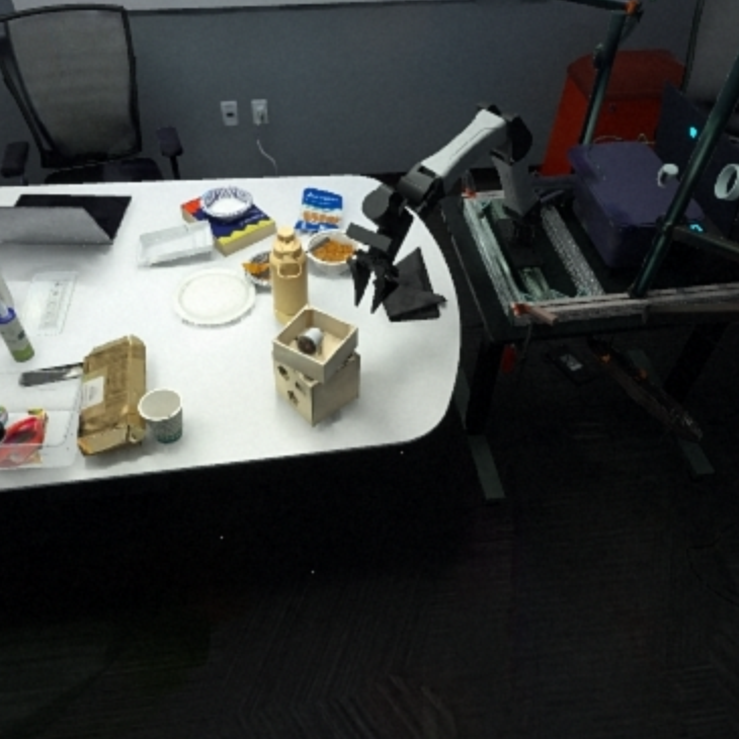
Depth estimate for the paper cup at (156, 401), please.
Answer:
1.4 m
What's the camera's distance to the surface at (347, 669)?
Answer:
1.8 m
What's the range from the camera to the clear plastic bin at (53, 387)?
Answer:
1.4 m
